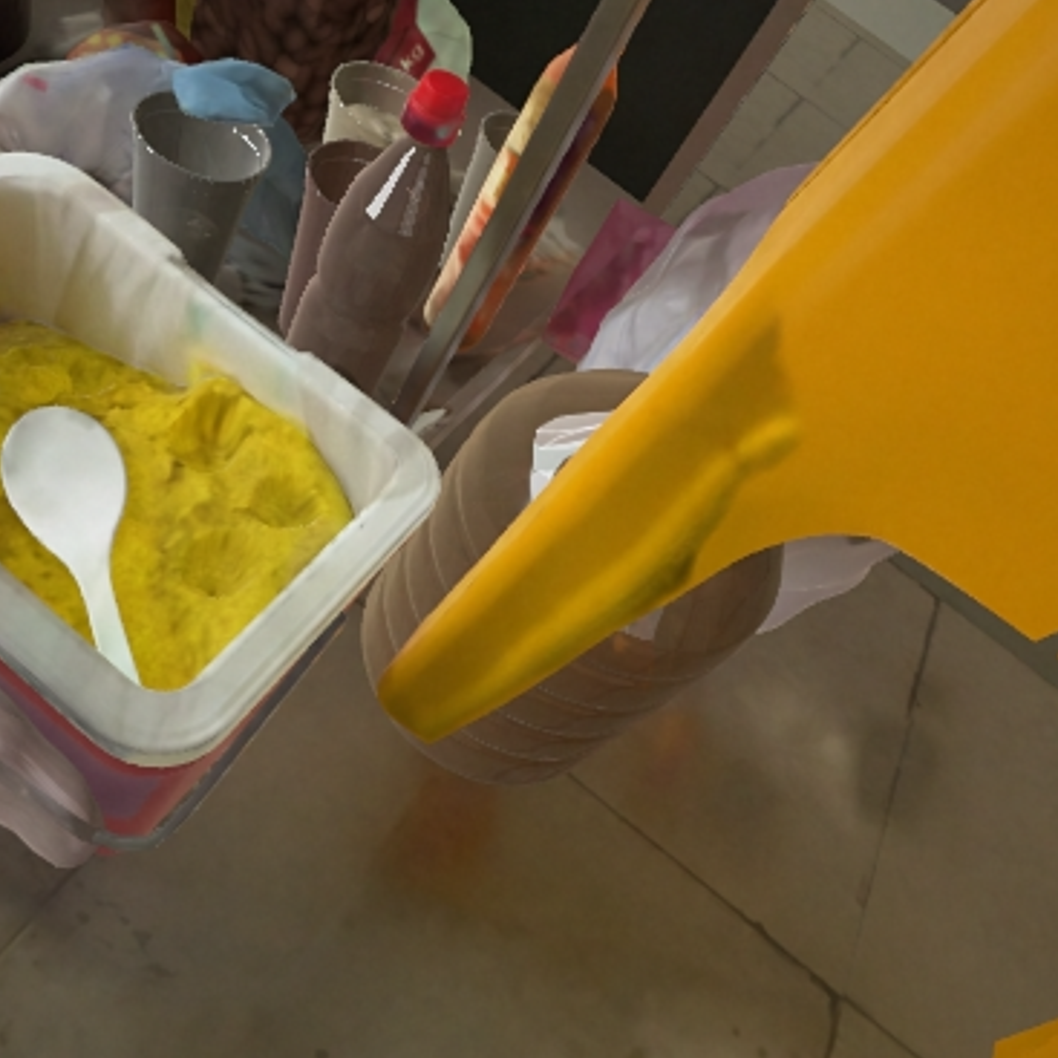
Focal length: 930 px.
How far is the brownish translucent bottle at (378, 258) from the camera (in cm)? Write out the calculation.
Real size ≈ 7.3 cm
Edges: (325, 232), (428, 283)
Apparent size = sqrt((428 - 325)^2 + (283 - 232)^2) = 115 px
Depth = focal length * real size / apparent size = 930 * 7.3 / 115 = 59.0 cm
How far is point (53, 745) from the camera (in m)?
0.46
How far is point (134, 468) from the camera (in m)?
0.56
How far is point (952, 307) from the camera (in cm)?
25.2
